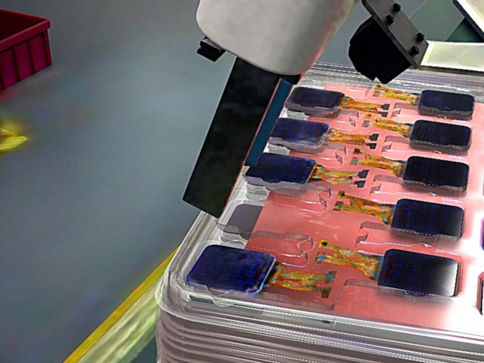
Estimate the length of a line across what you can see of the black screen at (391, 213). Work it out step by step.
Physical size ≈ 7.1 cm
Edges: (334, 205), (462, 224)
Apparent size = √((462 − 334)² + (224 − 205)²) = 129 px
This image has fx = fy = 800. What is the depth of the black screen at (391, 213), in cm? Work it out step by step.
Depth = focal length × physical size ÷ apparent size = 800 × 7.1 ÷ 129 = 44.0 cm
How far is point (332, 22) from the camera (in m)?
0.268
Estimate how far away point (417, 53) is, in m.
0.324
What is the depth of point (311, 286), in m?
0.380
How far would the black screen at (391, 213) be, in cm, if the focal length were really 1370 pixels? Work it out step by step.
Depth = focal length × physical size ÷ apparent size = 1370 × 7.1 ÷ 129 = 75.4 cm
